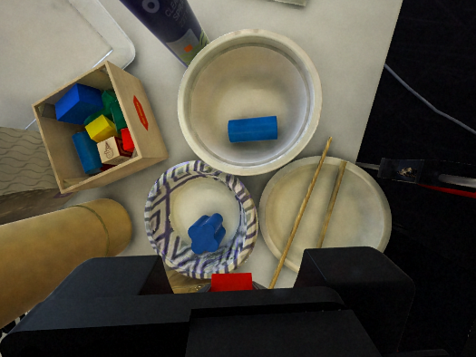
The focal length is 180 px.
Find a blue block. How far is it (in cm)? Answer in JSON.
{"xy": [250, 132], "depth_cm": 21.8}
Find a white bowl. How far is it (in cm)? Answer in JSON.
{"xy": [208, 90], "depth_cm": 23.7}
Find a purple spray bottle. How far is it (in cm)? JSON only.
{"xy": [172, 20], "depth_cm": 17.2}
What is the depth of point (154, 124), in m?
0.270
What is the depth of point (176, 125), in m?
0.273
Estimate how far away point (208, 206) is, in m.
0.263
